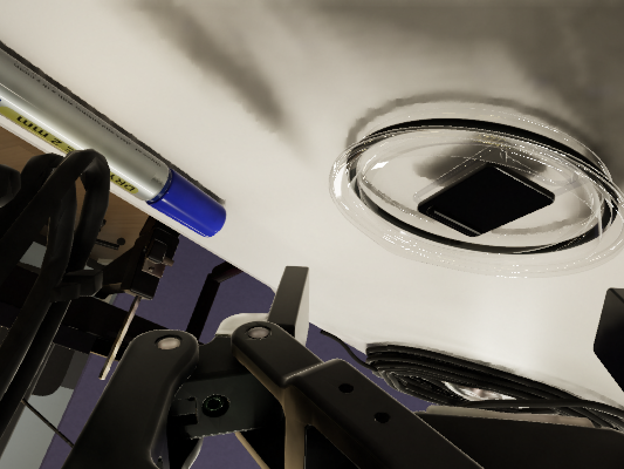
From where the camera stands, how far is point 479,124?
0.127 m

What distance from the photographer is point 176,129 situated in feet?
0.645

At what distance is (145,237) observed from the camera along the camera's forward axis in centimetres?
35.3

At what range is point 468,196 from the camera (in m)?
0.152

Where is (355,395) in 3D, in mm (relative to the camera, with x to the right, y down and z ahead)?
(7, 27, 88)

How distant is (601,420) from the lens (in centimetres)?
42.9

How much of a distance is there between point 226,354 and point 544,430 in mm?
65

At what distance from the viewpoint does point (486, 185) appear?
0.478 feet

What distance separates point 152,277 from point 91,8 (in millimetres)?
231

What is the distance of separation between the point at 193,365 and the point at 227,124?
3.84 inches

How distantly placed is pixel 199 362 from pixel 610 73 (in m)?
0.106

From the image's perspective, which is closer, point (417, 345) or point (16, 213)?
point (16, 213)

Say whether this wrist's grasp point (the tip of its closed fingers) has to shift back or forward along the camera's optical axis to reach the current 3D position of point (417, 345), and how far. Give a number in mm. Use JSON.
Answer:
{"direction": "forward", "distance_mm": 254}

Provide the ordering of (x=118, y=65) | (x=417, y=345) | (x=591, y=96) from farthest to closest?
(x=417, y=345), (x=118, y=65), (x=591, y=96)

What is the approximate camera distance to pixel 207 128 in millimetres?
188

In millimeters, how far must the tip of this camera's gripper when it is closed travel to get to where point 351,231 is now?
75

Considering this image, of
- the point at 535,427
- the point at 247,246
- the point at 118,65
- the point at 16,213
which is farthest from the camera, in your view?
the point at 247,246

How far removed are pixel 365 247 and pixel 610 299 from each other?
0.120m

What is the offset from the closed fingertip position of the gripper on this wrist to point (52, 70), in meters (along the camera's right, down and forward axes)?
(-0.133, -0.074, 0.015)

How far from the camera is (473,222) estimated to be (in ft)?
0.538

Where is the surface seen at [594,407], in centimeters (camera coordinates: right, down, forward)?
(20.6, 12.6, 38.2)

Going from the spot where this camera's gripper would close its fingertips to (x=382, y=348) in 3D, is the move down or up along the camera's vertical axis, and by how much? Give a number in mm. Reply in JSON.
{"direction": "down", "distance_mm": 82}

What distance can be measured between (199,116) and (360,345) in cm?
36.4

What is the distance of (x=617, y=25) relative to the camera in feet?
0.325

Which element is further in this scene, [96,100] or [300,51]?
[96,100]

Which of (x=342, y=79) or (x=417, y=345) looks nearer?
(x=342, y=79)

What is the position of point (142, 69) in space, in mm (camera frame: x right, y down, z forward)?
(-53, -52, 165)
